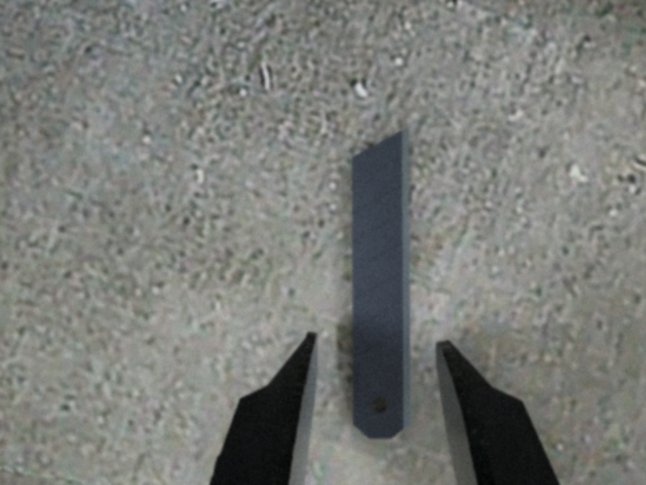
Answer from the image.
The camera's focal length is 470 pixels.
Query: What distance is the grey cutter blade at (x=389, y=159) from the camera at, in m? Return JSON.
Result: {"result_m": 0.147}
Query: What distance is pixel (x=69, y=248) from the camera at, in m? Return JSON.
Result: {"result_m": 0.157}
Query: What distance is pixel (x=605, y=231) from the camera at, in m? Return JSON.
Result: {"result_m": 0.142}
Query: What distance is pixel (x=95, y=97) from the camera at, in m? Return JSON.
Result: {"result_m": 0.159}
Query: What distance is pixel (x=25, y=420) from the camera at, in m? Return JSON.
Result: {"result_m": 0.156}
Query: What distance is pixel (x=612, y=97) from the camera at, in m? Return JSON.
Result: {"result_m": 0.144}
